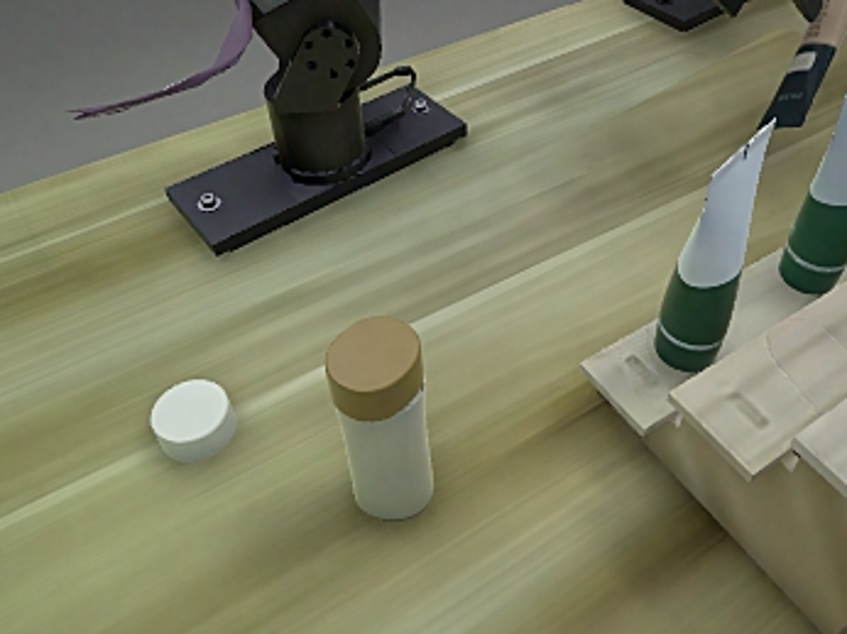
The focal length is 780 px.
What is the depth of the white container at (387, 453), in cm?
34.2
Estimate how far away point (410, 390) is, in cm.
31.2
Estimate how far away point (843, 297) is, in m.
0.38
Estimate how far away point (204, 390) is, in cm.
40.9
